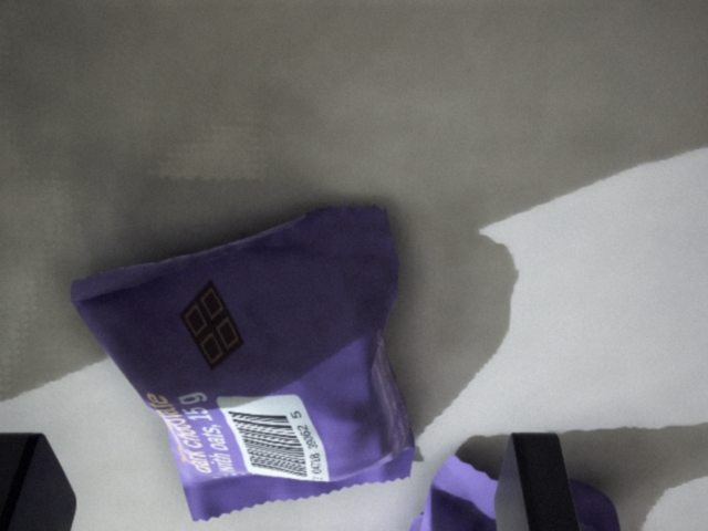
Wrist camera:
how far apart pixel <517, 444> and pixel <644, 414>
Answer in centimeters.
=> 6.3 cm.
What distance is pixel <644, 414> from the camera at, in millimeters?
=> 160 mm.
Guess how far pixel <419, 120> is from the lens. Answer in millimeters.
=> 110 mm.
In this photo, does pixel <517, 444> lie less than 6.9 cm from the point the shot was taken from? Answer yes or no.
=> No.
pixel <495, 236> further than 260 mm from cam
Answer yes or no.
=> No.
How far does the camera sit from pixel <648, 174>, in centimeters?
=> 11.8 cm.
